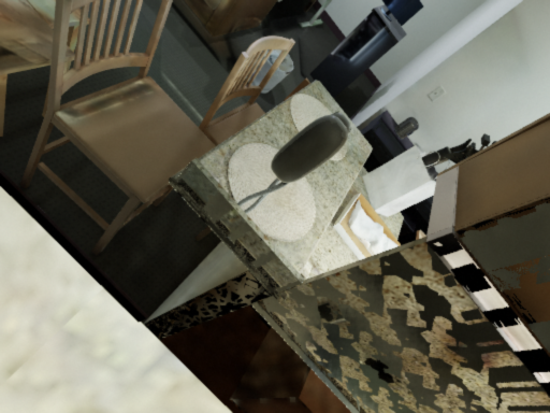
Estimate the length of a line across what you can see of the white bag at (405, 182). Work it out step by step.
Physical size ≈ 26.8 cm
Endpoints: (393, 158), (416, 203)
Apparent size = √((416 - 393)² + (203 - 158)²) = 51 px
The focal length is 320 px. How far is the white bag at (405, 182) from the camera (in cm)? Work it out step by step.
Distance from the camera = focal length × physical size / apparent size = 320 × 26.8 / 51 = 168.2 cm
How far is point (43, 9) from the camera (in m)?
1.443
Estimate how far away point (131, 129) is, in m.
1.258
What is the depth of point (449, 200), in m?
0.732
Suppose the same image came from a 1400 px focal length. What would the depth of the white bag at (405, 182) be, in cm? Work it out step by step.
Distance from the camera = focal length × physical size / apparent size = 1400 × 26.8 / 51 = 735.7 cm
